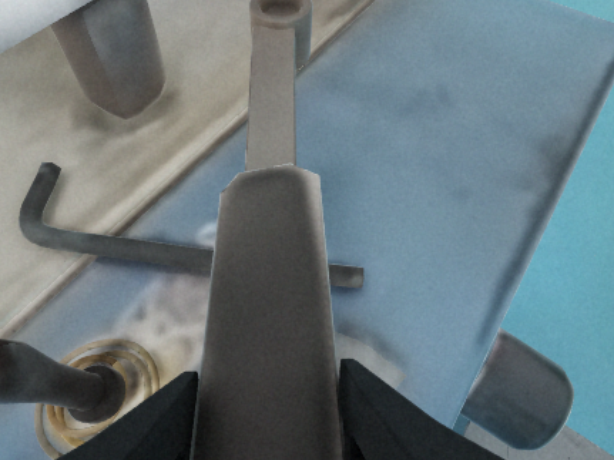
[request] Side offset from my fingertips to the dark grey hex key at [46, 239]? Round it.
[reply] Something like 4 inches left.
[request] Estimate how much forward motion is left before the fingertips draw level with the dark grey hex key at [46, 239]. Round it.
[reply] The dark grey hex key at [46, 239]: 4 inches.
